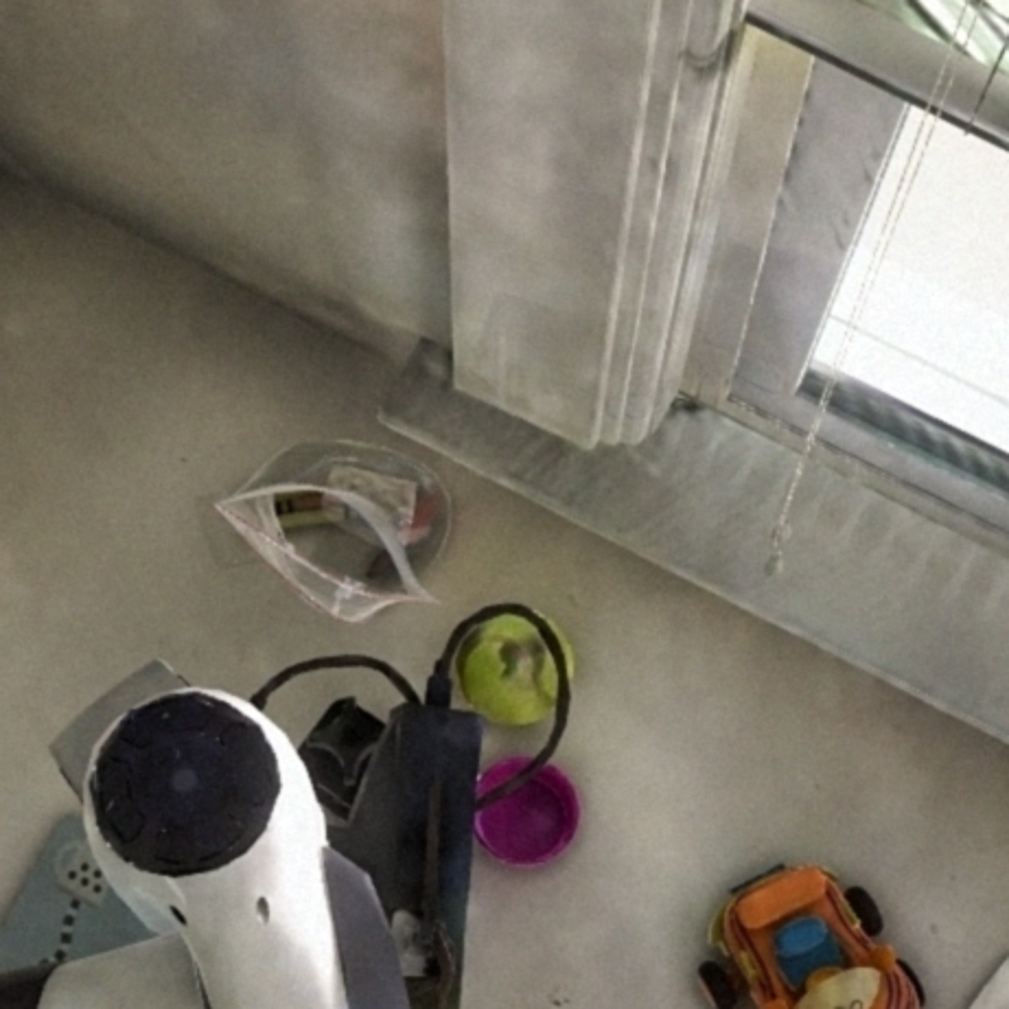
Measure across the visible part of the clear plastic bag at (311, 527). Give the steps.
Real span ≈ 14.1 cm
Edges: (197, 511), (444, 546)
Apparent span = √((444 − 197)² + (546 − 511)²) = 249 px
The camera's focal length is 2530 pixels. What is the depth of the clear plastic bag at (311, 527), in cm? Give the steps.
Distance from the camera = focal length × real span / apparent span = 2530 × 14.1 / 249 = 143.3 cm
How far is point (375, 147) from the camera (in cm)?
117.6
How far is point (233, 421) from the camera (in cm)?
145.2
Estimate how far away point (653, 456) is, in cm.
134.4
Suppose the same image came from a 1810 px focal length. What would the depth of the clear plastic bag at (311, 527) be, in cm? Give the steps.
Distance from the camera = focal length × real span / apparent span = 1810 × 14.1 / 249 = 102.5 cm
